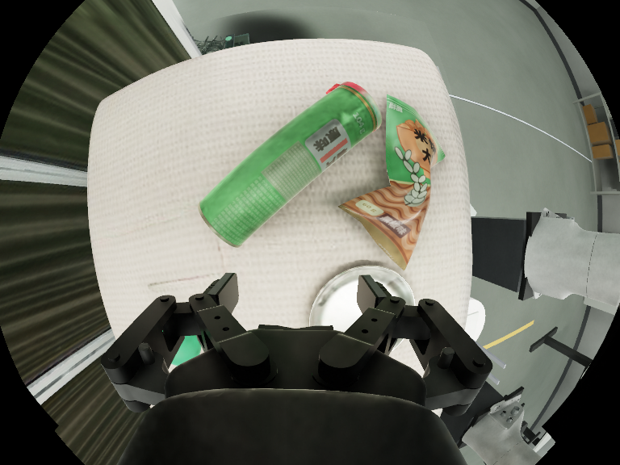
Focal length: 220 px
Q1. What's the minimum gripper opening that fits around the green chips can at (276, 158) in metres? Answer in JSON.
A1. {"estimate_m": 0.060}

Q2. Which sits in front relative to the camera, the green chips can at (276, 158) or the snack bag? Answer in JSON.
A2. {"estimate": "green chips can"}

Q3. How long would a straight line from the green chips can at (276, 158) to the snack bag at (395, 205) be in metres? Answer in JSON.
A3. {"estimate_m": 0.127}

